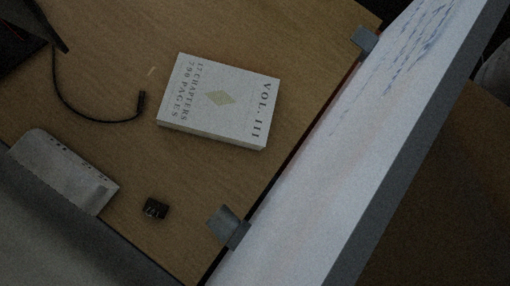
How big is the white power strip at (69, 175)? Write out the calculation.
Physical size ≈ 18.8 cm
Opposite edges: (20, 138), (106, 202)
Apparent size = √((106 - 20)² + (202 - 138)²) = 107 px
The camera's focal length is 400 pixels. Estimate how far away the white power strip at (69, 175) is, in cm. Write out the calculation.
Depth = focal length · physical size / apparent size = 400 · 18.8 / 107 = 70.3 cm
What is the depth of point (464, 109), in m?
0.974
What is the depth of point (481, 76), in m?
1.245
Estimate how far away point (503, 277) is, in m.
0.859
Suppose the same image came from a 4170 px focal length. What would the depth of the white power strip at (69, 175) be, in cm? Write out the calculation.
Depth = focal length · physical size / apparent size = 4170 · 18.8 / 107 = 732.7 cm
